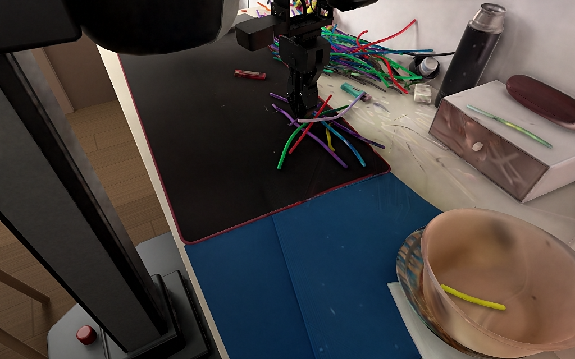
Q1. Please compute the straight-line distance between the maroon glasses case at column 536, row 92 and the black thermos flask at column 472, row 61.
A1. around 5.2 inches

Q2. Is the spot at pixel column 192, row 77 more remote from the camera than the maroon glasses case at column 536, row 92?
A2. yes

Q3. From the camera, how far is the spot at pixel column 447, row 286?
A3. around 17.3 inches

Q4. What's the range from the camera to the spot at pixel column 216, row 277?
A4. around 18.6 inches

